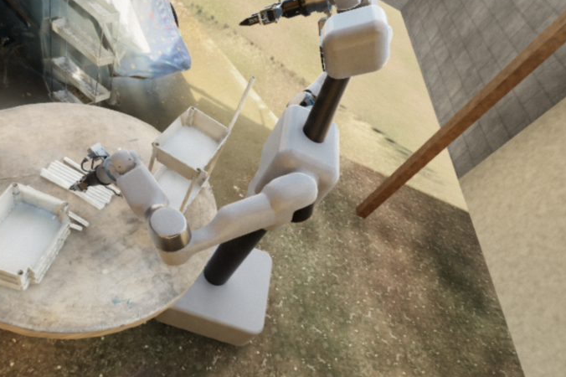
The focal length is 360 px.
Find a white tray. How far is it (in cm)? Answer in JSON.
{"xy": [176, 142], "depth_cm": 126.7}
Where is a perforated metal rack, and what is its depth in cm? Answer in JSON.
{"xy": [91, 47], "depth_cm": 202.4}
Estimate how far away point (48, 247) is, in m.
1.084
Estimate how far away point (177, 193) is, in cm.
146.3
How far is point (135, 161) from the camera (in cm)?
105.1
